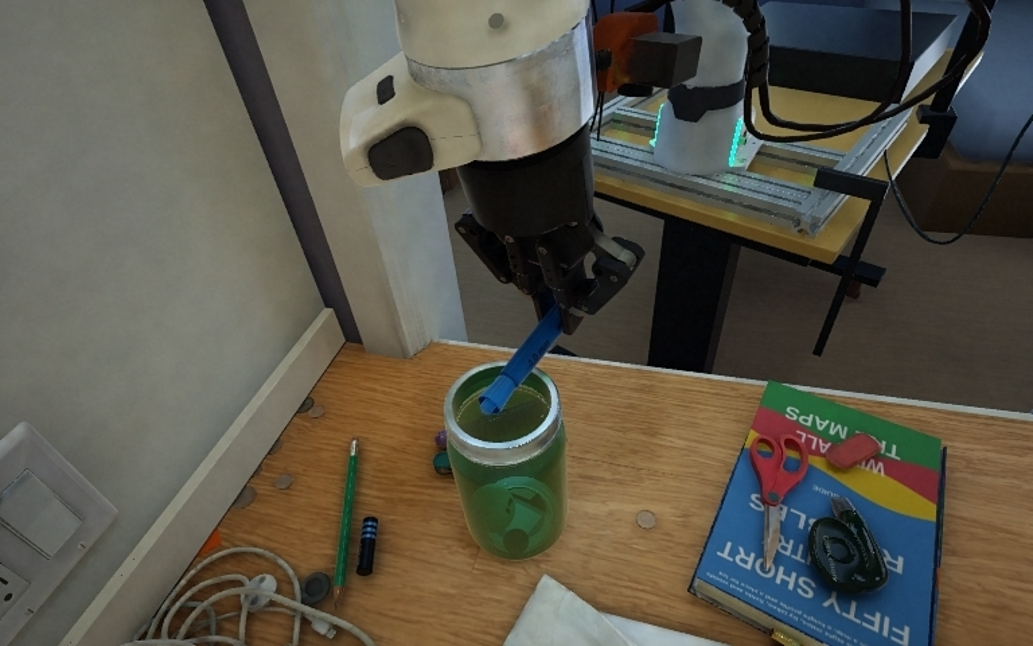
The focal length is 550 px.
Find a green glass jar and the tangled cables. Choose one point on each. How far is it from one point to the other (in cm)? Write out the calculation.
Green glass jar: pixel (506, 505), depth ≈ 40.9 cm
Tangled cables: pixel (210, 638), depth ≈ 42.6 cm
Difference across the image ≈ 25.6 cm
Depth difference = 42.6 - 40.9 = 1.7 cm
Distance = √(difference across the image² + depth difference²) = √(25.6² + 1.7²) = 25.7 cm
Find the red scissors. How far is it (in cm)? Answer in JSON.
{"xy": [783, 481], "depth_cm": 47.3}
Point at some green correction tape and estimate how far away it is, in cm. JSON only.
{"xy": [831, 545], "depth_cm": 42.0}
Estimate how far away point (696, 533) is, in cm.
48.8
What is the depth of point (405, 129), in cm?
24.4
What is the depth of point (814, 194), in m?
0.854
